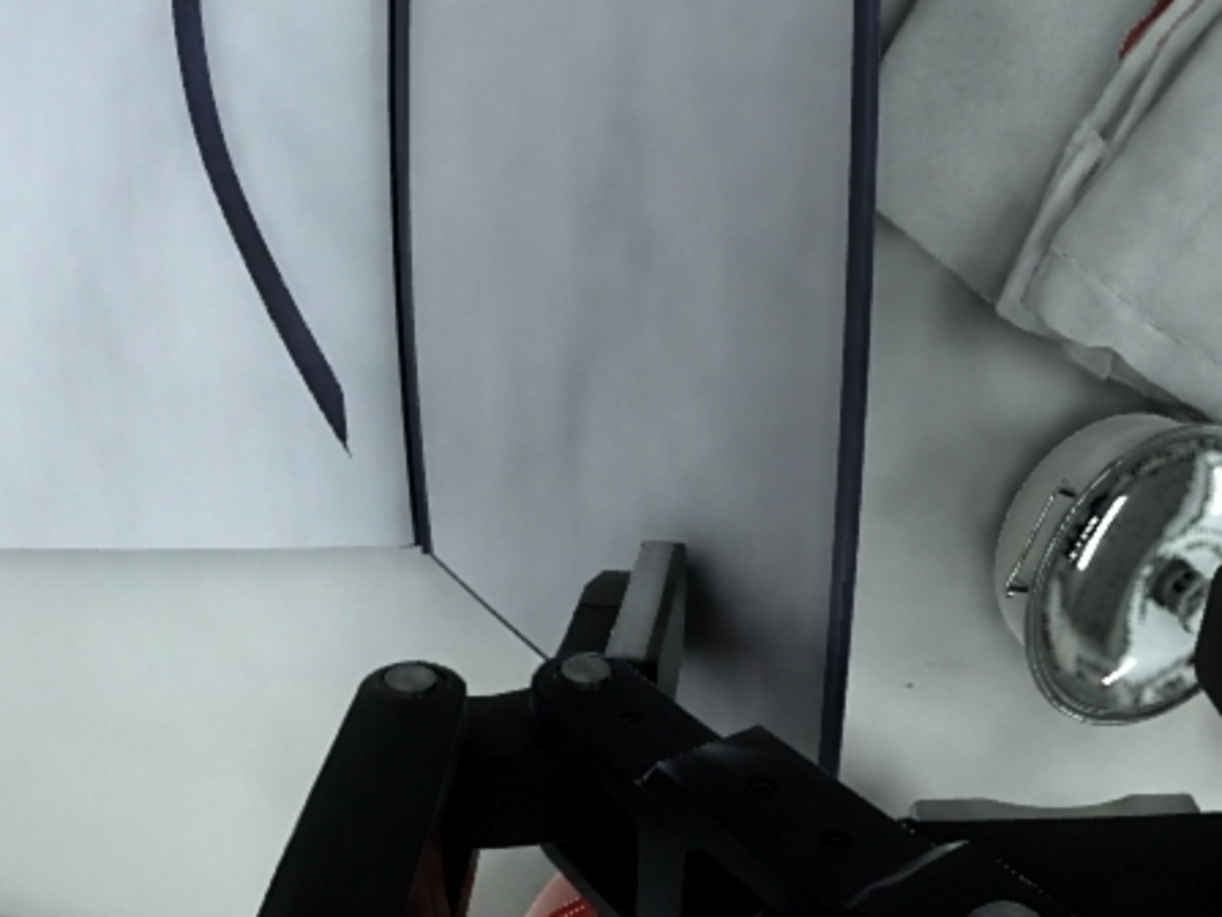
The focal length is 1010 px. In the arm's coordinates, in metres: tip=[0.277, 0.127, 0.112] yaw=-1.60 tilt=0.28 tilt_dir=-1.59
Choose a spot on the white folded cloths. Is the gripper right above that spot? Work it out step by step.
White folded cloths: pixel (1144, 197)
Going straight down, the gripper lands at: (762, 387)
Gap right in the image ≈ 0.098 m
Gap up in the image ≈ 0.059 m
Image right, in the arm's axes = (cos(yaw), sin(yaw)) = (cos(-1.60), sin(-1.60)) = (-0.029, -1.000)
Image up, in the arm's axes = (-sin(yaw), cos(yaw)) = (1.000, -0.029)
Move = gap right · image right + gap up · image up = 0.098 · (-0.029, -1.000) + 0.059 · (1.000, -0.029) = (0.056, -0.100) m
Target = tip + move = (0.277, 0.127) + (0.056, -0.100) = (0.333, 0.027) m
Distance to move = √(0.056² + (-0.100)²) = 0.115 m
Lined up (within 0.02 m)? 0.115 ≥ 0.02, so no
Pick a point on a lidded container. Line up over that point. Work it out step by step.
Lidded container: pixel (1076, 459)
Going straight down, the gripper lands at: (762, 387)
Gap right in the image ≈ 0.091 m
Gap up in the image ≈ -0.018 m
Image right, in the arm's axes = (cos(yaw), sin(yaw)) = (cos(-1.60), sin(-1.60)) = (-0.029, -1.000)
Image up, in the arm's axes = (-sin(yaw), cos(yaw)) = (1.000, -0.029)
Move = gap right · image right + gap up · image up = 0.091 · (-0.029, -1.000) + (-0.018) · (1.000, -0.029) = (-0.021, -0.090) m
Target = tip + move = (0.277, 0.127) + (-0.021, -0.090) = (0.256, 0.037) m
Distance to move = √((-0.021)² + (-0.090)²) = 0.092 m
Lined up already (within 0.02 m)? 0.092 ≥ 0.02, so no
